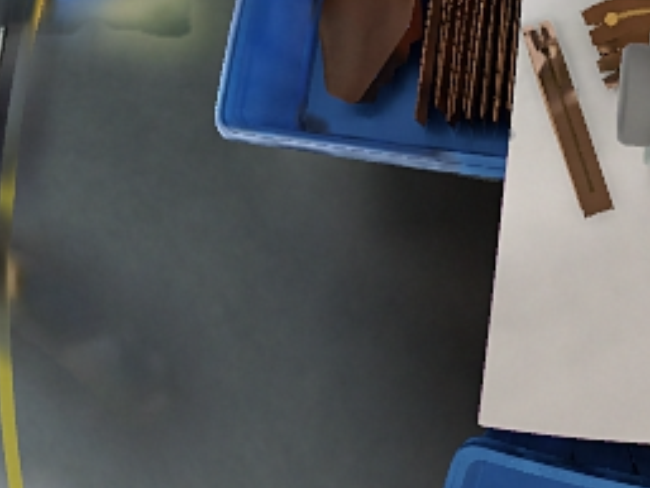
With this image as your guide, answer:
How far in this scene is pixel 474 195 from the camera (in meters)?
1.364

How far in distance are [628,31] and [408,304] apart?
0.987 m

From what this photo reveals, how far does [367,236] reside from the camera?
4.825 feet

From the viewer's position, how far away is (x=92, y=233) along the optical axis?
182.5 centimetres

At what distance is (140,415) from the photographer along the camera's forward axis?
179.6 cm

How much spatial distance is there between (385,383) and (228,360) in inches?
17.33

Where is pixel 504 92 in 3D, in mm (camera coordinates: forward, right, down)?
(843, 260, -220)

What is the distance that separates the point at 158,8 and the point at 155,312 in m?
0.877

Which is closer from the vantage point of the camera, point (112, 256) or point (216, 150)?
point (216, 150)

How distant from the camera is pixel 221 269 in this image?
164.0 cm

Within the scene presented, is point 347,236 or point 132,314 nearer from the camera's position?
point 347,236

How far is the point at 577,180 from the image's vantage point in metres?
0.564

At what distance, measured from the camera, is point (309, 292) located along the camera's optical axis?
60.64 inches

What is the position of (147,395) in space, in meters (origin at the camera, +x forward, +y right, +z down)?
(1.777, -0.540, 0.462)

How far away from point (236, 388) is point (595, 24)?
1367mm

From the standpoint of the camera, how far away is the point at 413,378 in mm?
1450

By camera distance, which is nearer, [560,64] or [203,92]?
[560,64]
